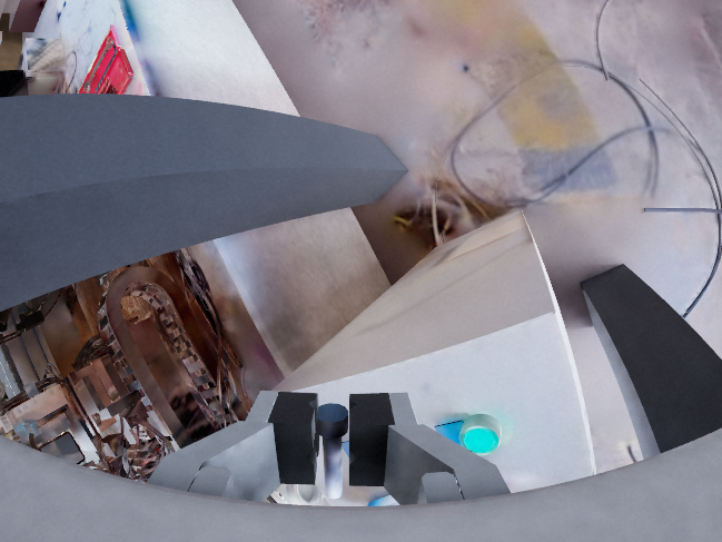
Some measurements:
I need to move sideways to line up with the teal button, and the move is 88 millimetres to the right.
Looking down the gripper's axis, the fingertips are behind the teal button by 104 millimetres.
